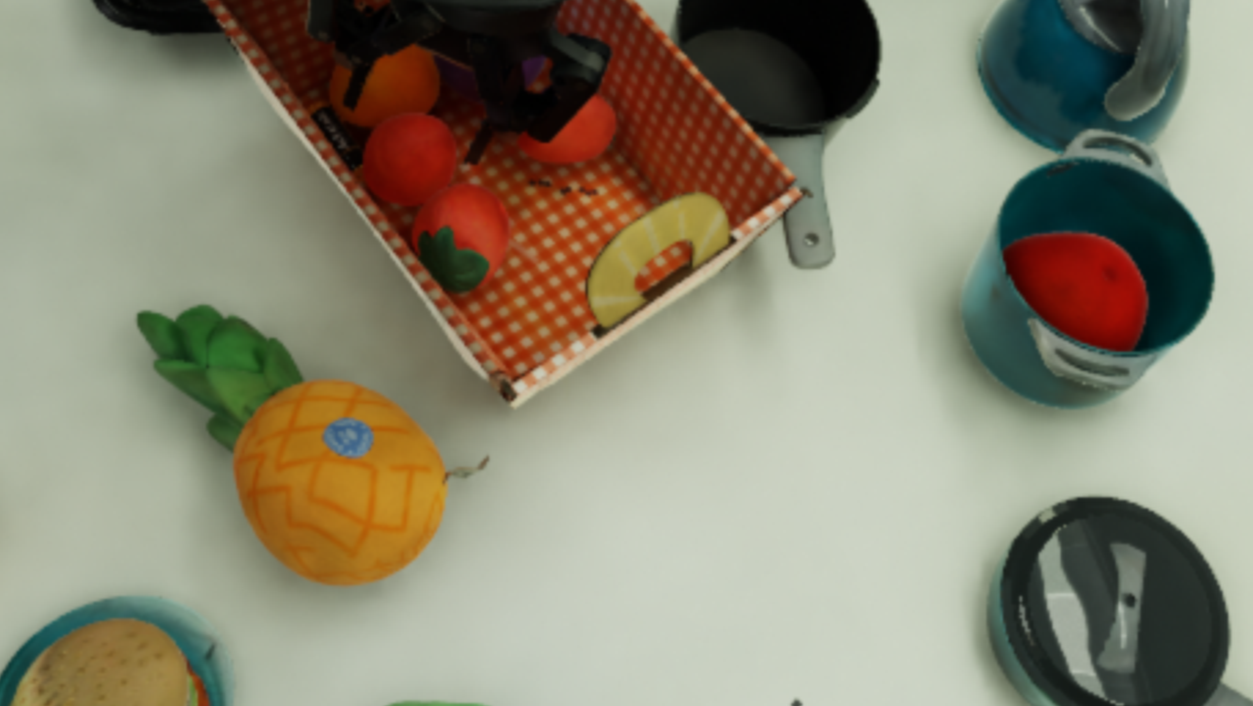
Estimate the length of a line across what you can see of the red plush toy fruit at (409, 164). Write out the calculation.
Real span ~ 4.8 cm
Edges: (409, 112), (409, 205)
Span in pixels = 205 - 112 = 93 px
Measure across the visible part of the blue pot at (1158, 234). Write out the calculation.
Real span ~ 13.3 cm
Edges: (983, 365), (1174, 195)
Span in pixels = sqrt((1174 - 983)**2 + (365 - 195)**2) = 256 px
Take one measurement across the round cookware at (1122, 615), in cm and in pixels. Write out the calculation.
Real span ~ 11.2 cm
Edges: (1002, 615), (1227, 615)
Span in pixels = 1227 - 1002 = 225 px
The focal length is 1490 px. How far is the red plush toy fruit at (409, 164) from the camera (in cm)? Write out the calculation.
Distance = focal length * real span / span in pixels = 1490 * 4.8 / 93 = 76.9 cm
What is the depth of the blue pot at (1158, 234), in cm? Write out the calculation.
Distance = focal length * real span / span in pixels = 1490 * 13.3 / 256 = 77.4 cm
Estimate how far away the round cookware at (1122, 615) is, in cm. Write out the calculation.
Distance = focal length * real span / span in pixels = 1490 * 11.2 / 225 = 74.2 cm
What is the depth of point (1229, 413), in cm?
80.8
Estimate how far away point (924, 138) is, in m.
0.87
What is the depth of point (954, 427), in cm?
78.1
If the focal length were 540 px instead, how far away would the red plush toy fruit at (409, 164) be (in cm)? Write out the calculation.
Distance = focal length * real span / span in pixels = 540 * 4.8 / 93 = 27.9 cm
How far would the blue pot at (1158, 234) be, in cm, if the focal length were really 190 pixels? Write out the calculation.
Distance = focal length * real span / span in pixels = 190 * 13.3 / 256 = 9.9 cm
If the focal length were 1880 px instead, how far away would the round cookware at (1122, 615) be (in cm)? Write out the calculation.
Distance = focal length * real span / span in pixels = 1880 * 11.2 / 225 = 93.6 cm
